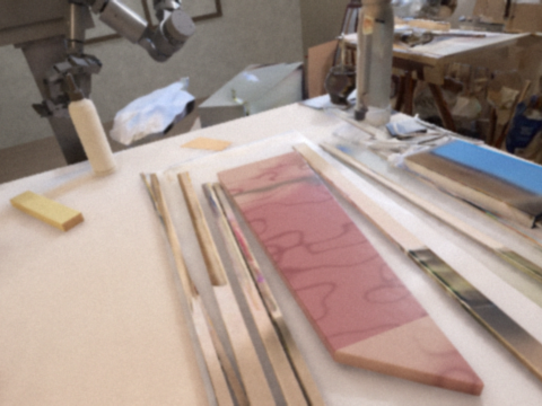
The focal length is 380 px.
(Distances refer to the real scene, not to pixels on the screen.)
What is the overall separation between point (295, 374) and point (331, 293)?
106 millimetres

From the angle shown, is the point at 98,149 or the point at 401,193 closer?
the point at 401,193

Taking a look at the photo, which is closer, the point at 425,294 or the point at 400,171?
the point at 425,294

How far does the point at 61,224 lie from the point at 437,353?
0.668 m

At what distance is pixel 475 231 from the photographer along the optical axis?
59.3 centimetres

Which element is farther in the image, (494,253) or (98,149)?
(98,149)

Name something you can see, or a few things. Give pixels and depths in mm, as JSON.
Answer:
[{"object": "red panel", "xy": [379, 323], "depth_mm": 433}, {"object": "long thin strip", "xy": [475, 307], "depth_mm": 453}, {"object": "wood strip", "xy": [227, 301], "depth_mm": 497}, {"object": "blue brown box", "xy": [471, 166], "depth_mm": 707}]

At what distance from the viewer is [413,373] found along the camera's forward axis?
387 mm

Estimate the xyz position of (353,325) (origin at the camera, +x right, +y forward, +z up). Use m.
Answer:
(0.091, 0.433, -0.135)

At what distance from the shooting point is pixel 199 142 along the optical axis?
3.396 ft

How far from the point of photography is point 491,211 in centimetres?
62.9

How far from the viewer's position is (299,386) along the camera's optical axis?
1.332 ft

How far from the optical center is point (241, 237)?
60.5cm

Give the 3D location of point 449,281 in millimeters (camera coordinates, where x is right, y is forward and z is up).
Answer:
(218, 489, -96)

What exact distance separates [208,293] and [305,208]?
0.211 meters

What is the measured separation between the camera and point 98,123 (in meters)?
0.881

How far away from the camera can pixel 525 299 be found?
1.602 ft

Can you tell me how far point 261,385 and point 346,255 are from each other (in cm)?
20.9
